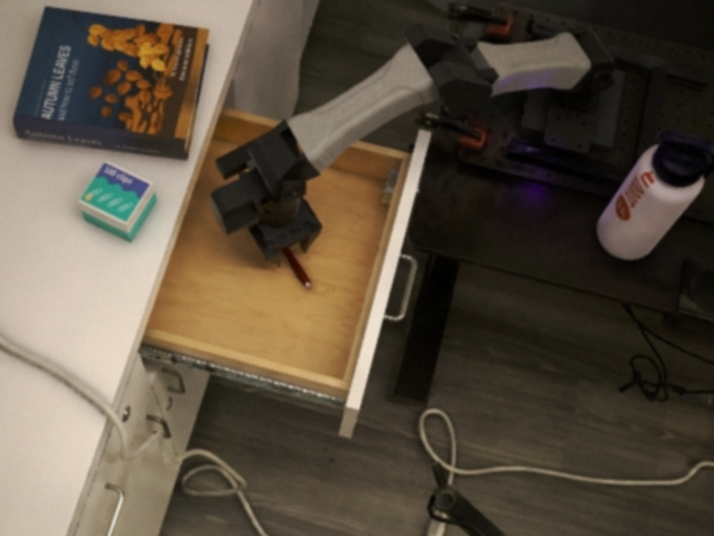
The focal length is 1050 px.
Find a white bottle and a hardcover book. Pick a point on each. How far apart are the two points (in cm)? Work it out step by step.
White bottle: pixel (628, 222), depth ~ 146.2 cm
Hardcover book: pixel (114, 96), depth ~ 144.5 cm
Difference in the image plane ~ 73.5 cm
Depth difference = 146.2 - 144.5 = 1.7 cm
Straight-line distance = sqrt(difference in the image plane**2 + depth difference**2) = sqrt(73.5**2 + 1.7**2) = 73.5 cm
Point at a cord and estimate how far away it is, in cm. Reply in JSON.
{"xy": [435, 531], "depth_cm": 212.8}
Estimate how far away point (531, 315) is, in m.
2.33
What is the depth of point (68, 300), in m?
1.38
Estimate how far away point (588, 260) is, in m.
1.55
